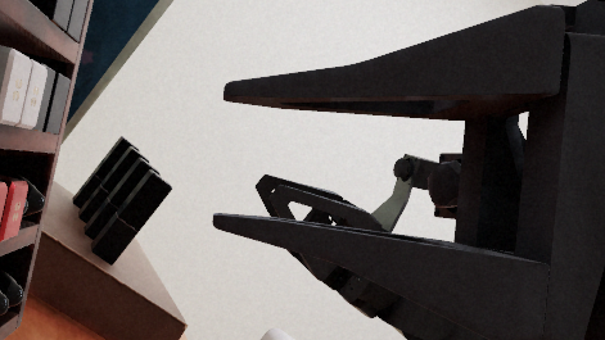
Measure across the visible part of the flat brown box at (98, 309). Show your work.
Actual size: about 3.3 cm
Opposite edges: (87, 327), (110, 291)
Size in the image = sqrt((110 - 87)^2 + (327 - 291)^2) = 43 px
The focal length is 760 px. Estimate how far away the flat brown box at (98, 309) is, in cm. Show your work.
Distance from the camera = focal length * actual size / size in the image = 760 * 3.3 / 43 = 58.3 cm
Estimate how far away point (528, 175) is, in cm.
18.2
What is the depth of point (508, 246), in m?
0.21
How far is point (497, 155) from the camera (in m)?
0.21
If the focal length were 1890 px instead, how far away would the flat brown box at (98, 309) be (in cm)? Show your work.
Distance from the camera = focal length * actual size / size in the image = 1890 * 3.3 / 43 = 145.0 cm
